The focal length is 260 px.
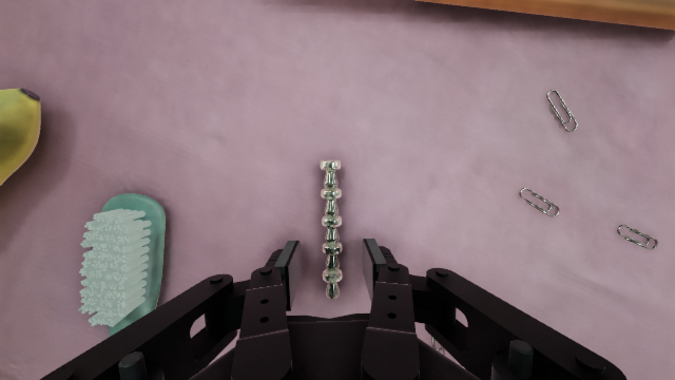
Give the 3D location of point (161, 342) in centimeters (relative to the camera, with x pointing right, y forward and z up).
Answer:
(-5.1, 7.6, -4.4)

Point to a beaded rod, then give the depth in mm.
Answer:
(330, 220), 146 mm

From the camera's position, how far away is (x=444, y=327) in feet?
0.34

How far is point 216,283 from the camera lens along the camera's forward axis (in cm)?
10.1

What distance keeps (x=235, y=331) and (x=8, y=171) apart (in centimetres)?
14.9

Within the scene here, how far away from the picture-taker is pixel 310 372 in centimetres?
6.1

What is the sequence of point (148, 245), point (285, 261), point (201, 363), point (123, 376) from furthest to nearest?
point (148, 245), point (285, 261), point (201, 363), point (123, 376)

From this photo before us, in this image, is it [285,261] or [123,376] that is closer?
[123,376]

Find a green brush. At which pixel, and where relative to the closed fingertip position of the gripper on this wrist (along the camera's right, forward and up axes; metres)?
(124, 236), offset (-0.106, -0.016, 0.016)

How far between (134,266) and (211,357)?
0.273ft

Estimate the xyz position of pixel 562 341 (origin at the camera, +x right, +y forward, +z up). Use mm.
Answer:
(59, 68, -39)

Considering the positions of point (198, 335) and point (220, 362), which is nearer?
point (220, 362)

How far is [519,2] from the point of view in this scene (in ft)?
0.43

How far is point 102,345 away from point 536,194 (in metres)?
0.21

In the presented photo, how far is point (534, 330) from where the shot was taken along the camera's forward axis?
0.236 ft

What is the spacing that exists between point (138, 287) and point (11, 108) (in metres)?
0.11

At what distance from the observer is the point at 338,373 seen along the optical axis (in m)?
0.06

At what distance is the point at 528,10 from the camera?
135 millimetres

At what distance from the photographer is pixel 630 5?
0.13 metres
